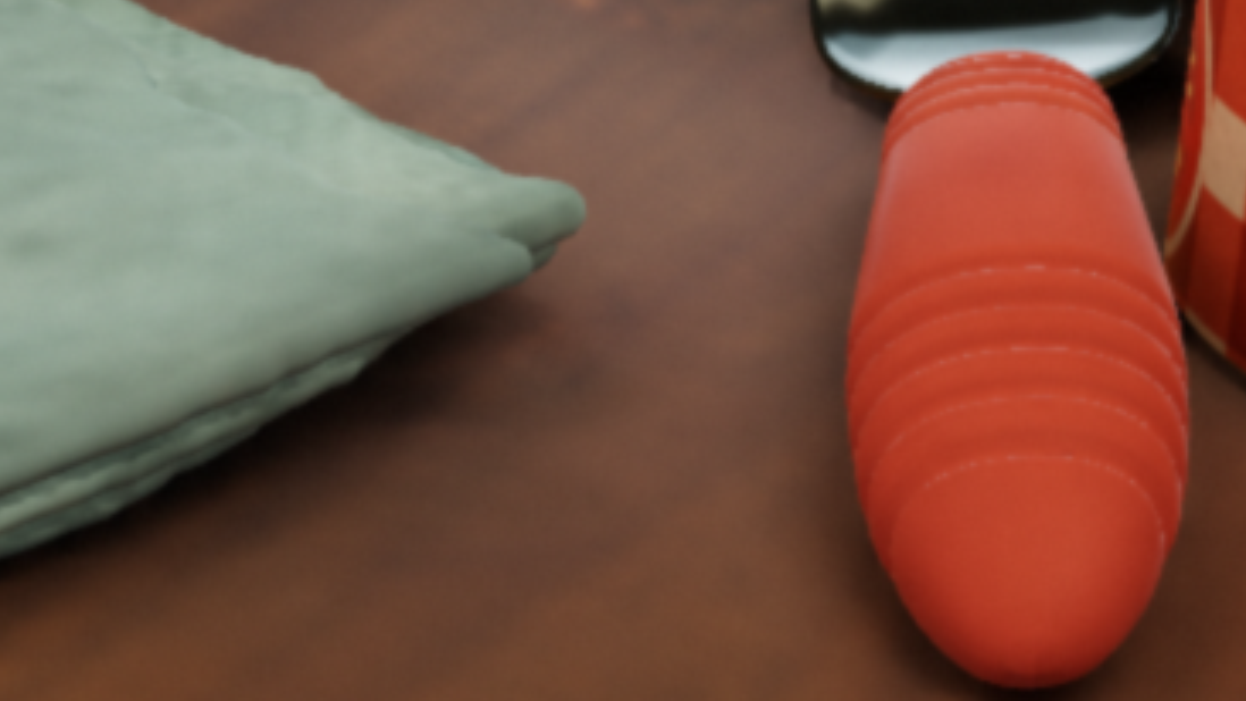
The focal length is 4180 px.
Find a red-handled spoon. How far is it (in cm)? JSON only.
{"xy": [1057, 267], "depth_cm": 27.8}
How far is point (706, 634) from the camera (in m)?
0.26
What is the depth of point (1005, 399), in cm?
26.5
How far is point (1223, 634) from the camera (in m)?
0.27
